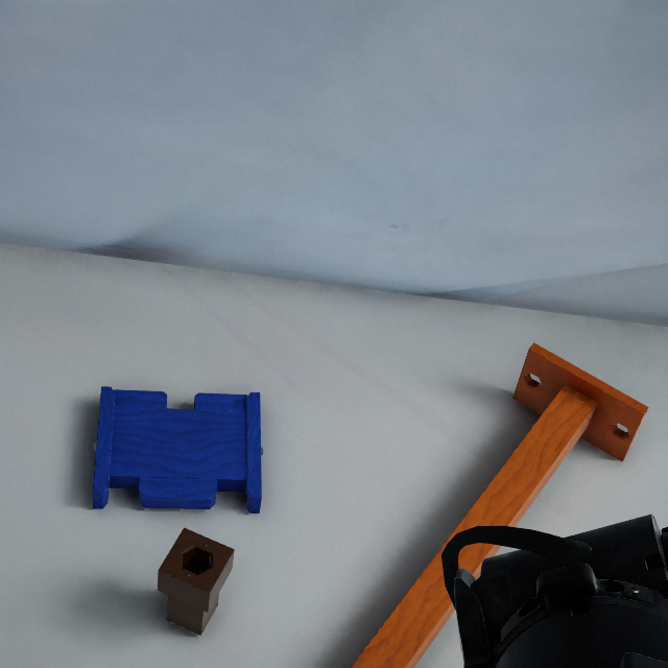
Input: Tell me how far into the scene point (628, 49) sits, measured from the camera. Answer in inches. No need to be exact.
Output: 26 inches.
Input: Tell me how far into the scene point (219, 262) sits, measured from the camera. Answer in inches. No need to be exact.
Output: 33 inches.
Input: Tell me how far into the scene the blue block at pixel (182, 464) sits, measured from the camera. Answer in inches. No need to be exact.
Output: 28 inches.
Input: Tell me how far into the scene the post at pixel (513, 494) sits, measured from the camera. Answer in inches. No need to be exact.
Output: 28 inches.
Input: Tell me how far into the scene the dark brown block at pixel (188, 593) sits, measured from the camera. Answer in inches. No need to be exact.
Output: 25 inches.
